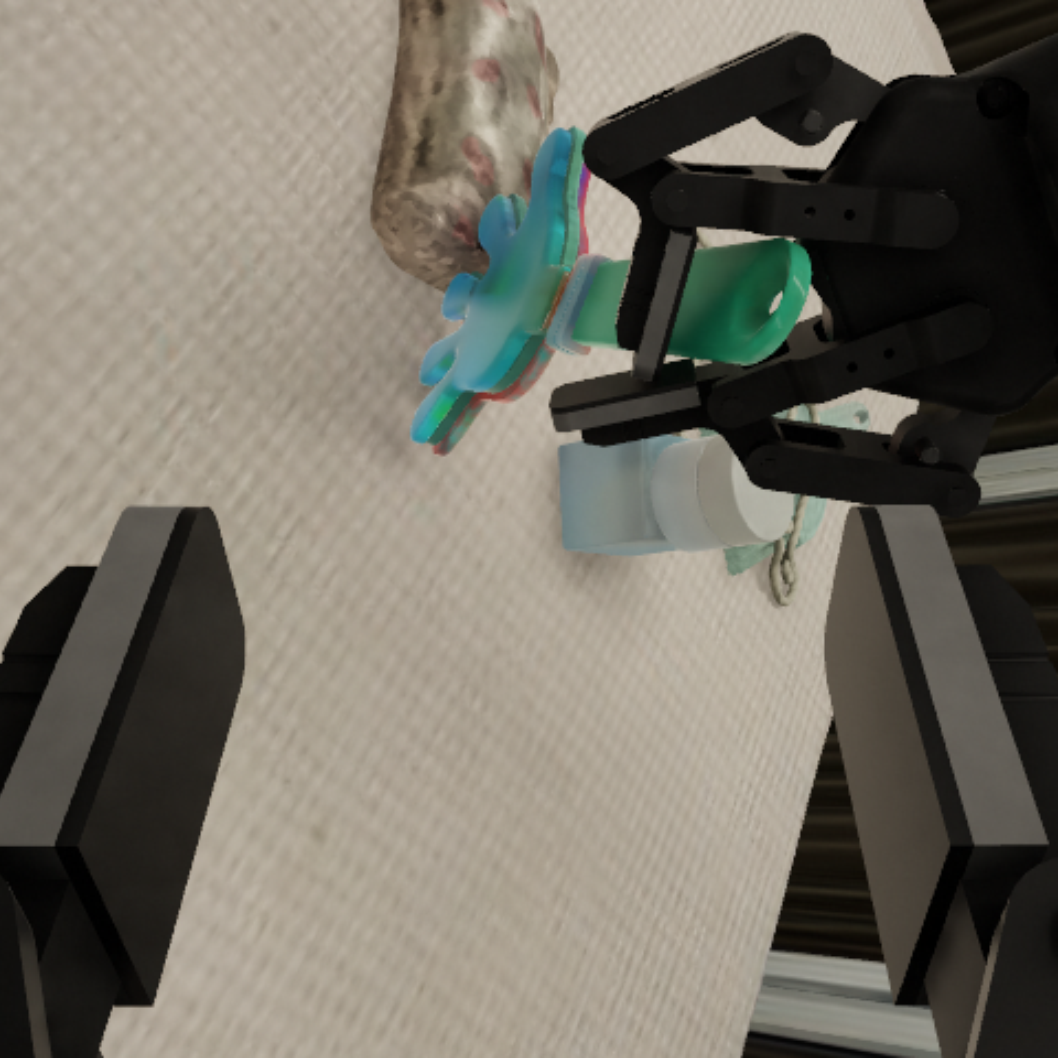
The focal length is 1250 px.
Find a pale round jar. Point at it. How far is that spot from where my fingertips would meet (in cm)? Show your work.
Where the fingertips would meet: at (532, 593), depth ≈ 11.6 cm
Pale round jar: at (675, 521), depth ≈ 54.7 cm
Ahead = object depth - fingertip depth = 54.7 - 11.6 = 43.1 cm
Right of the fingertips ≈ 4.7 cm
Down from the fingertips ≈ -0.9 cm
Straight-line distance = √(ahead² + right² + down²) = √(43.1² + 4.7² + (-0.9)²) = 43.4 cm
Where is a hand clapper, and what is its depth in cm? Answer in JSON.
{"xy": [503, 307], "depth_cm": 44.3}
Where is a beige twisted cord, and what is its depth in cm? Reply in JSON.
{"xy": [787, 565], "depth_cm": 70.4}
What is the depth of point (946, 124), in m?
0.281
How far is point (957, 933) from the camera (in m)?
0.087
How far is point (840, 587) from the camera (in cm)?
11.6
